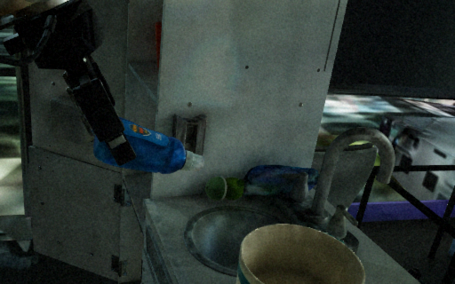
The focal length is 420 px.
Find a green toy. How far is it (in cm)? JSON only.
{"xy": [214, 191], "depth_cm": 64.8}
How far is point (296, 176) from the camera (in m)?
0.652
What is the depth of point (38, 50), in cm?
32.1
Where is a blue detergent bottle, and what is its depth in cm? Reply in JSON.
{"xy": [159, 148], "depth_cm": 47.5}
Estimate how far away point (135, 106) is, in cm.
84.4
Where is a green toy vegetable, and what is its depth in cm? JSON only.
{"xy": [235, 193], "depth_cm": 66.2}
